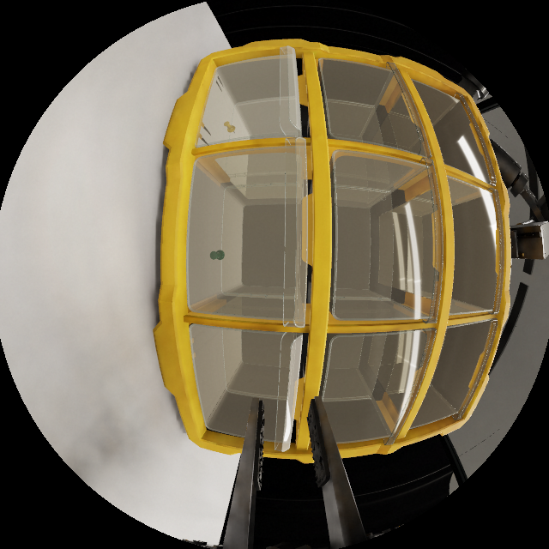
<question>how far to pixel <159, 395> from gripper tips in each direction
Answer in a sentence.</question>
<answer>Move the gripper 9.7cm left, 1.2cm down and 0.9cm forward.</answer>
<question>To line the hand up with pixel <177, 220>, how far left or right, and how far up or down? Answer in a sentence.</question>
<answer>Shift 7.1cm left and 11.4cm up.</answer>
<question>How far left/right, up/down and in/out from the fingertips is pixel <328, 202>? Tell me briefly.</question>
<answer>2.4cm right, 12.2cm up and 3.0cm forward in the hand's frame.</answer>
